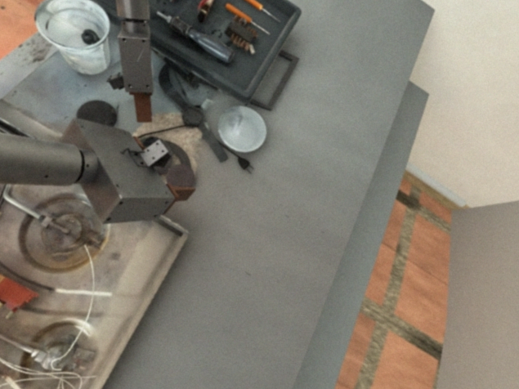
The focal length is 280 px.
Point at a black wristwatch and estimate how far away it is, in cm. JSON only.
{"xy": [194, 113], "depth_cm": 62.5}
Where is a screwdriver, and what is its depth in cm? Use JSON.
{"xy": [225, 51], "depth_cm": 60.3}
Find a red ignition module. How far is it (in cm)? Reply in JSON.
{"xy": [6, 288], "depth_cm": 42.0}
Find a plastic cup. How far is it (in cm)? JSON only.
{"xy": [78, 22], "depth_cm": 55.9}
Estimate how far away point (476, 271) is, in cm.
168.9
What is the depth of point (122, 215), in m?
0.33
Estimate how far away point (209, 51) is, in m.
0.61
